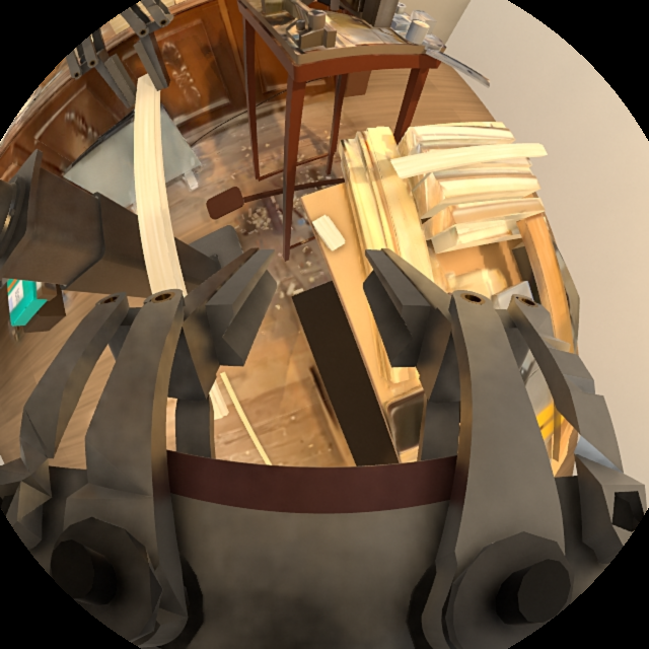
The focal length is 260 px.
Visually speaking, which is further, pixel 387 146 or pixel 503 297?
pixel 387 146

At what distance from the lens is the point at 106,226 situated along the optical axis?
13.40 inches

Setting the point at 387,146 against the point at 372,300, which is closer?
the point at 372,300

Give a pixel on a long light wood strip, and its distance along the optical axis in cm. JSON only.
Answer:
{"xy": [166, 270], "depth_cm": 15.3}

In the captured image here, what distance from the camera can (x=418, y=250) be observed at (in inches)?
12.27

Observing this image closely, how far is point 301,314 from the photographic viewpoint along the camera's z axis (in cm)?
112.1

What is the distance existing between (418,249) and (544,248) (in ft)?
0.631

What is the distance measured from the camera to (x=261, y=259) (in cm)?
9.7

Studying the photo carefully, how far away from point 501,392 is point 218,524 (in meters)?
0.033

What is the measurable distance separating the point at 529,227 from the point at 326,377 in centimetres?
99.9

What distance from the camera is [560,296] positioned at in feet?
0.857

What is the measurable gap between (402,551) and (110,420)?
32 mm

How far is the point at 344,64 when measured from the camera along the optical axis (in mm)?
220

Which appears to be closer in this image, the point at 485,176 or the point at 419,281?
the point at 419,281

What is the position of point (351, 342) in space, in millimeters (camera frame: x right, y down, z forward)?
(120, 79, 1140)

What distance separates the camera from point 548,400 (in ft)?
0.949

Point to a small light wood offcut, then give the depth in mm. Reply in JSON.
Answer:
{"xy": [326, 230], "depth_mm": 324}

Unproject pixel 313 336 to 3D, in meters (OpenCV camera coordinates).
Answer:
(-0.047, 0.051, 1.128)

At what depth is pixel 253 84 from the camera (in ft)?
1.509
